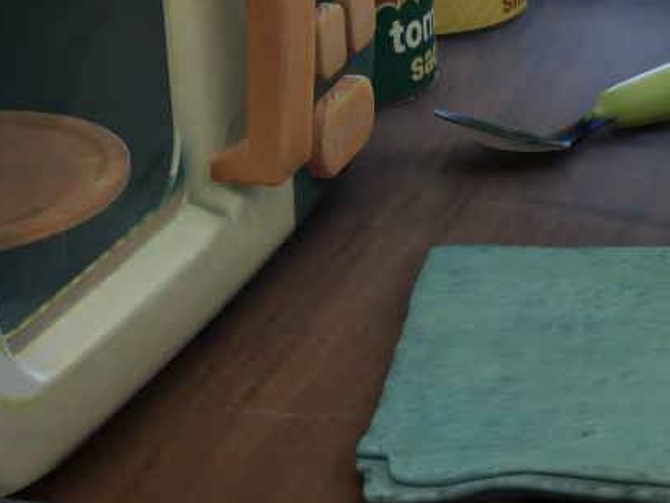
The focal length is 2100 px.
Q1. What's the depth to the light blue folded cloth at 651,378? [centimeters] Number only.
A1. 43.0

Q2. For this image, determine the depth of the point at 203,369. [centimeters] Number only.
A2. 46.2

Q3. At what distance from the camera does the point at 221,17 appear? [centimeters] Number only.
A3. 48.6

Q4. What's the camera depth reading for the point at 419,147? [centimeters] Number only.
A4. 57.8

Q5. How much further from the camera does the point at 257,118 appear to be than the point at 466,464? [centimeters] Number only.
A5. 7.3

